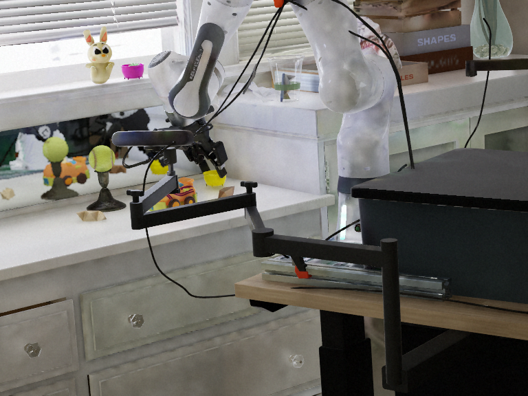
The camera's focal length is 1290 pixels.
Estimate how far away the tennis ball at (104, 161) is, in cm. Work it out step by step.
Actual span ≈ 6.3 cm
Edge pixels: (92, 149), (111, 168)
Span in pixels = √((111 - 92)² + (168 - 149)²) = 27 px
Depth = focal length × actual span / span in pixels = 1290 × 6.3 / 27 = 301.0 cm
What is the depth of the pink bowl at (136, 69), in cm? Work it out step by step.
Actual span ≈ 5.2 cm
Edge pixels: (122, 72), (143, 70)
Span in pixels = √((143 - 122)² + (72 - 70)²) = 21 px
Depth = focal length × actual span / span in pixels = 1290 × 5.2 / 21 = 319.4 cm
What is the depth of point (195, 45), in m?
2.917
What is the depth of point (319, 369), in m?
3.136
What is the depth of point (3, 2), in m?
2.996
